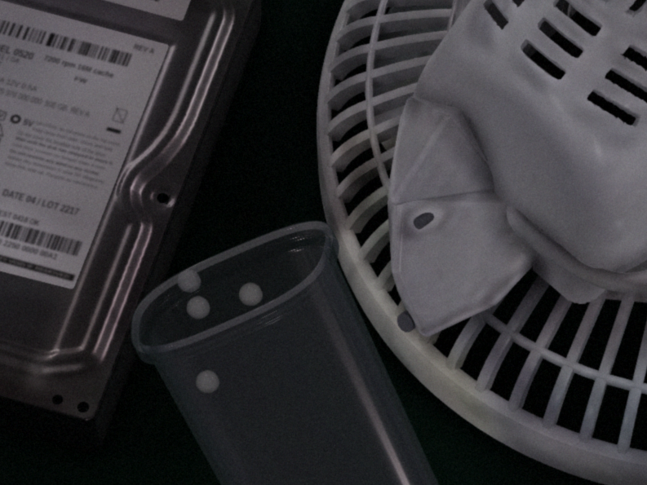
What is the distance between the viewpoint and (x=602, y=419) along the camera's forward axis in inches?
24.68

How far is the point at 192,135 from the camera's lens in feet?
2.08

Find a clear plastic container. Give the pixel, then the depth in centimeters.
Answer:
(260,411), 57.2 centimeters

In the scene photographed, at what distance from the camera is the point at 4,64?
64.2 centimetres

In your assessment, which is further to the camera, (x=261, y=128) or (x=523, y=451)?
(x=261, y=128)

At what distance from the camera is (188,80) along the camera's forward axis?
2.103 feet

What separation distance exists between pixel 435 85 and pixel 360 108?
0.234 ft

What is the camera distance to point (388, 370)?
0.63 metres

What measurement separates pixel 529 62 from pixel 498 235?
51 millimetres

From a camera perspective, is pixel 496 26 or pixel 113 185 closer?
pixel 496 26

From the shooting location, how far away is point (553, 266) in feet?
1.87

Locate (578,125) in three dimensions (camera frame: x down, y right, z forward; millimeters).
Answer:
(-27, 59, 537)

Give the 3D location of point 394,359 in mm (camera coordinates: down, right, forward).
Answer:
(32, 19, 633)

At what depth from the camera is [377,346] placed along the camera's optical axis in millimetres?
635

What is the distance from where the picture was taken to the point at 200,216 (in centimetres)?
65.1

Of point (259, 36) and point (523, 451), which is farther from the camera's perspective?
point (259, 36)

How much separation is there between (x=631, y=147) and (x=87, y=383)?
0.16m

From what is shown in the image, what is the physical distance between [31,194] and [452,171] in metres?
0.12
